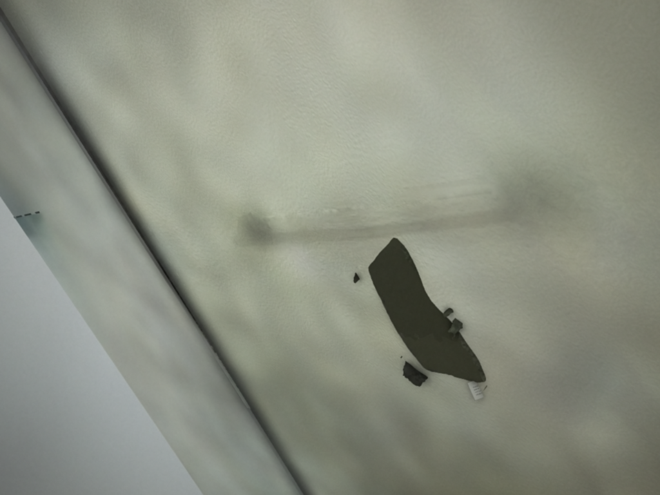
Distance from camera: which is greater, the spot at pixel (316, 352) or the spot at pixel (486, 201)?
spot at pixel (316, 352)

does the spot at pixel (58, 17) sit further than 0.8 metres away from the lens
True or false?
True

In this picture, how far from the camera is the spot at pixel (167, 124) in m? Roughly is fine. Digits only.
1.4

